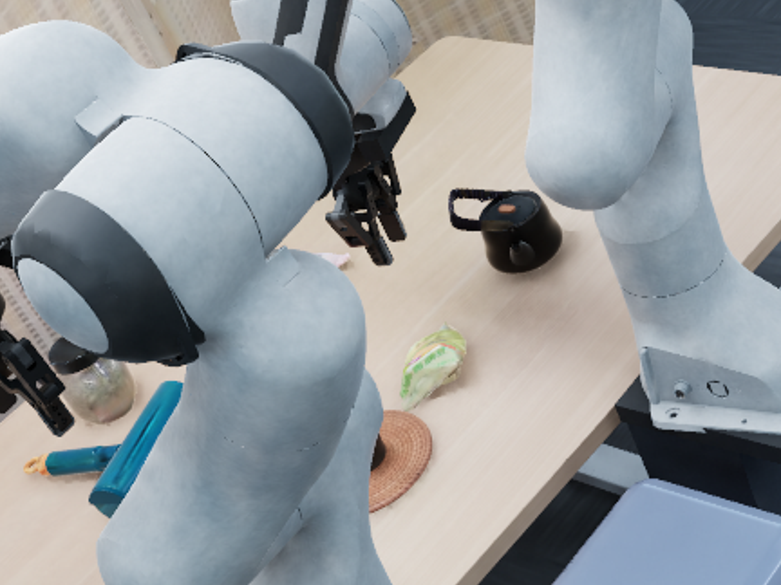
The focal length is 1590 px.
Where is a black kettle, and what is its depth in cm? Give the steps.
Location: (545, 239)
Edges: (504, 272), (507, 189)
Size in the image = √((507 − 504)² + (272 − 189)²) = 83 px
Real size ≈ 10.3 cm
Depth = focal length × real size ÷ size in the image = 1590 × 10.3 ÷ 83 = 197.3 cm
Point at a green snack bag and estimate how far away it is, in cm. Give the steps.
Location: (440, 360)
Edges: (401, 386), (464, 340)
Size in the image = √((464 − 401)² + (386 − 340)²) = 78 px
Real size ≈ 8.8 cm
Depth = focal length × real size ÷ size in the image = 1590 × 8.8 ÷ 78 = 179.4 cm
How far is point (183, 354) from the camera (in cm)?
91.0
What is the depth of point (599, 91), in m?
1.326
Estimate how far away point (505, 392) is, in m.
1.736
